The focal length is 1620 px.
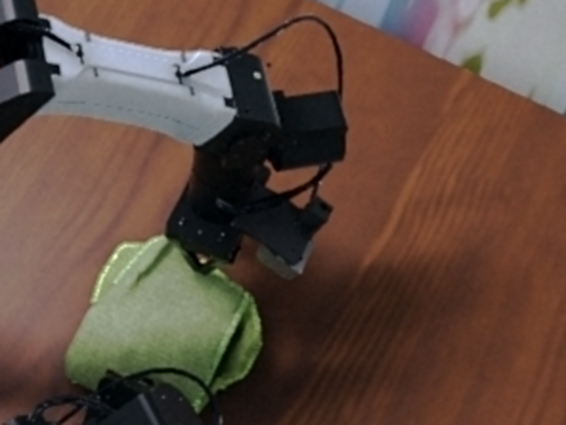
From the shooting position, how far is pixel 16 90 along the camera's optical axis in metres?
1.137

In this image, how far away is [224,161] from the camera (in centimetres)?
133.4

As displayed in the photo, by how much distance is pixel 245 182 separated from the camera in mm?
1403

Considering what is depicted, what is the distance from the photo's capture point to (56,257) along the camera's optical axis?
1563mm

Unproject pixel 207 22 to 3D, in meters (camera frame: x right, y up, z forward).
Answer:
(-0.079, 0.200, 1.690)

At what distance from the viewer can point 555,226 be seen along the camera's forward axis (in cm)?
162.1

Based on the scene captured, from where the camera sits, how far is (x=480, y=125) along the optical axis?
1664mm

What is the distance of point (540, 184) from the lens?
164.0 centimetres

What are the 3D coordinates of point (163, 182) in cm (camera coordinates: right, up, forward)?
(-11.9, 3.0, 160.6)

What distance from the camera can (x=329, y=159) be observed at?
140.2 centimetres

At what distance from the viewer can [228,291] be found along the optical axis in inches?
60.04
